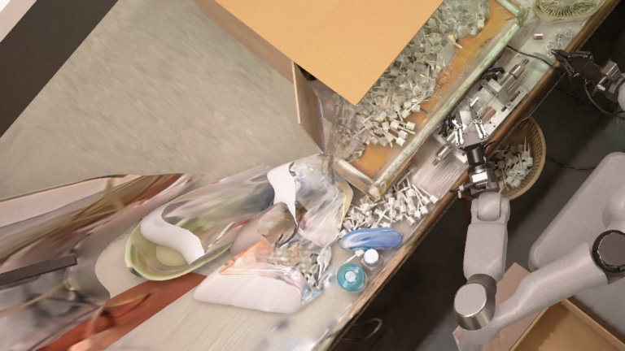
[request] How far away does the green shallow container at (137, 253) sit from the point where this was shot?
1: 1.38 metres 2: 2.01 metres 3: 2.93 metres
[reply] 3
[request] What's the depth to the blue elongated rounded container at (380, 241)?
1: 2.80 metres 2: 1.40 metres 3: 0.35 metres 4: 0.70 metres
[reply] 1
[request] From the camera, how far is the surface at (167, 205)?
1: 4.50 metres 2: 2.86 metres 3: 1.16 metres 4: 1.82 metres
[reply] 2
